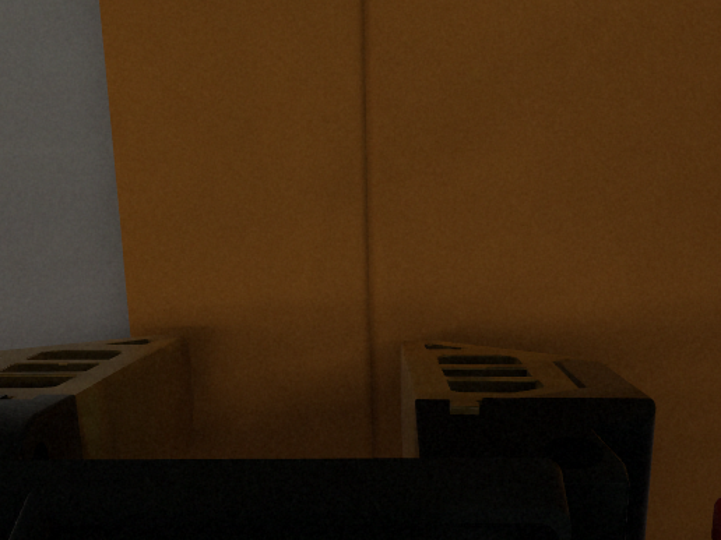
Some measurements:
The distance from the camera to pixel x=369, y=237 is 224 millimeters.
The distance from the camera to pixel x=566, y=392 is 152 millimeters.
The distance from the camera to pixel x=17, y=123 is 217 millimeters.
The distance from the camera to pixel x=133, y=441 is 177 millimeters.
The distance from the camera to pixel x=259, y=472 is 127 millimeters.
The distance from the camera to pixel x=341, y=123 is 215 millimeters.
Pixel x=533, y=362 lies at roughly 180 millimeters from the camera.
